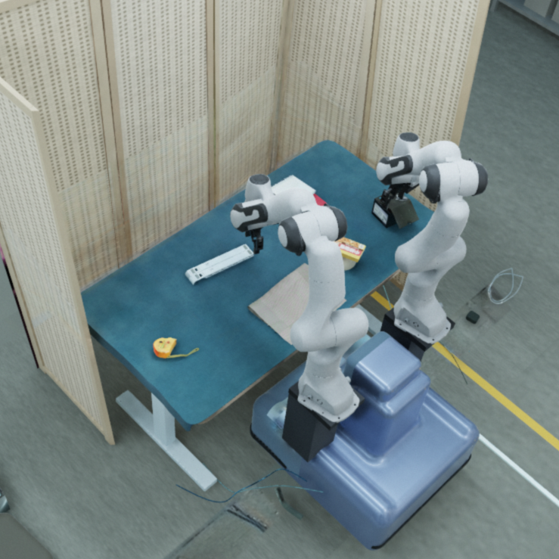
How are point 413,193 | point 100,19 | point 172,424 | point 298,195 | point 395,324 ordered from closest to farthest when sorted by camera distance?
point 298,195 → point 100,19 → point 395,324 → point 172,424 → point 413,193

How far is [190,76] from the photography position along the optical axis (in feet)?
11.139

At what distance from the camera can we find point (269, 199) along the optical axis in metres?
2.817

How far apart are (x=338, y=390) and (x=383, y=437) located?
14.96 inches

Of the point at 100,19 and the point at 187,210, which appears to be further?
the point at 187,210

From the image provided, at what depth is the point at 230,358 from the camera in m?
3.074

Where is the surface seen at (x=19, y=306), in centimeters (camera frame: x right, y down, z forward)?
(-104.3, 11.0, 351.7)

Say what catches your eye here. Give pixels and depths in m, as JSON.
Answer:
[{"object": "white folded stand", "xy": [209, 269], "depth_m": 3.305}]

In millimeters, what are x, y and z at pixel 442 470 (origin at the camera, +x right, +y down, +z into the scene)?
(622, 729, 3267)

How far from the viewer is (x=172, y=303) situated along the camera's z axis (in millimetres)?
3212

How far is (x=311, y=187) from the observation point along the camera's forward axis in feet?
12.013

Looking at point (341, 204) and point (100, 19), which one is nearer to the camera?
point (100, 19)

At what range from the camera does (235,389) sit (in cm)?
299.1

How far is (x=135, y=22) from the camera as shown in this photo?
3.024 metres

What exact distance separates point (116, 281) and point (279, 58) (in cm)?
134.5

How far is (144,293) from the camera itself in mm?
3232

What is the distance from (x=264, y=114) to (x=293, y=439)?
1.623m

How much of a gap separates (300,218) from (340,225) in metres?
0.126
